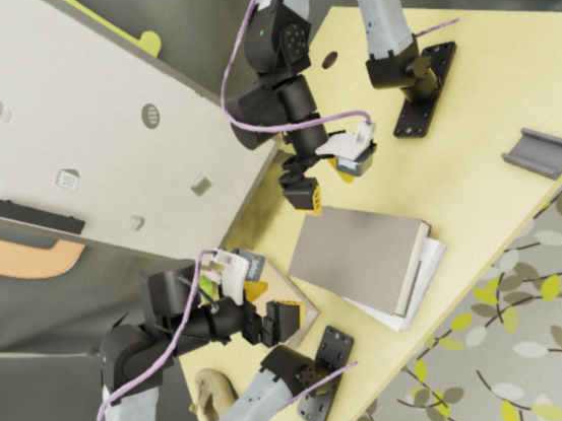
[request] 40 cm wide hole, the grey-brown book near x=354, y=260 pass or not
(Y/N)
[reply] Y
